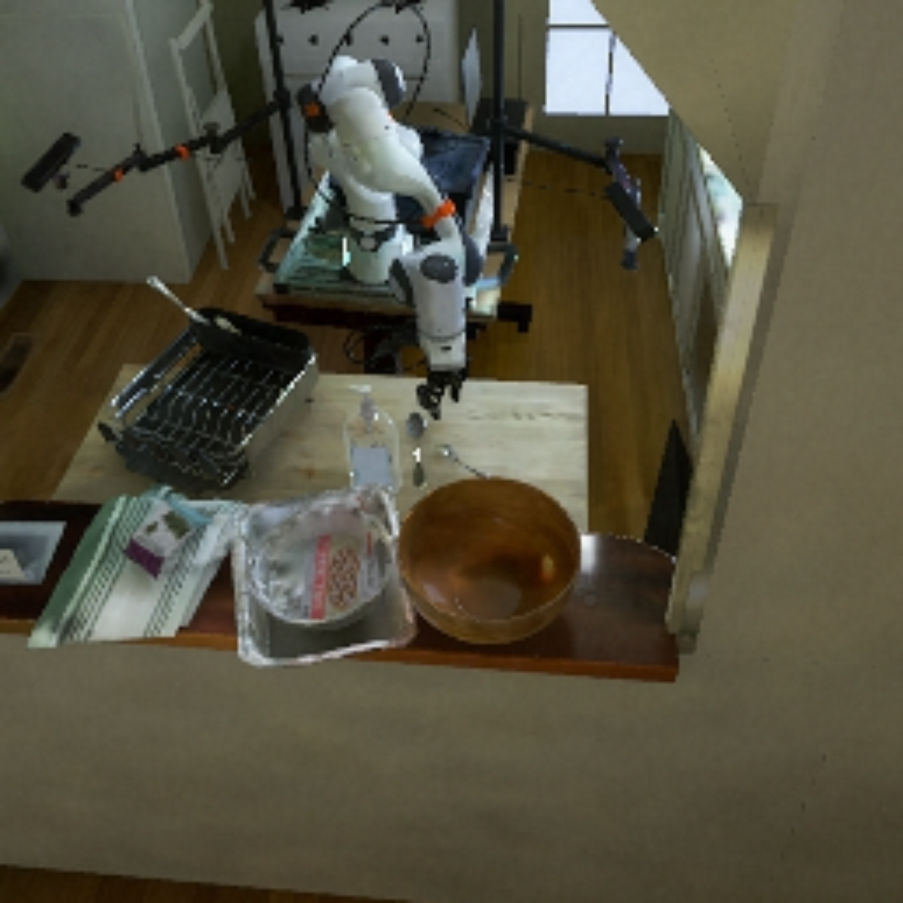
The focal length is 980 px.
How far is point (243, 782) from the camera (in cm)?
192.6
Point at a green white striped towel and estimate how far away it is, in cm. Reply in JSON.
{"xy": [103, 586], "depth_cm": 159.4}
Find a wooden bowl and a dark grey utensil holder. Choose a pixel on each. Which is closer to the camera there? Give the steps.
Wooden bowl: at (502, 537), depth ≈ 161.0 cm
Dark grey utensil holder: at (253, 334), depth ≈ 216.4 cm
Comparison: 161.0 < 216.4
Closer to the camera: wooden bowl
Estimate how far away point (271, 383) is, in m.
2.145
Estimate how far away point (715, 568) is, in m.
1.378
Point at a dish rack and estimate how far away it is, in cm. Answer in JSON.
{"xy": [152, 372], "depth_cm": 211.0}
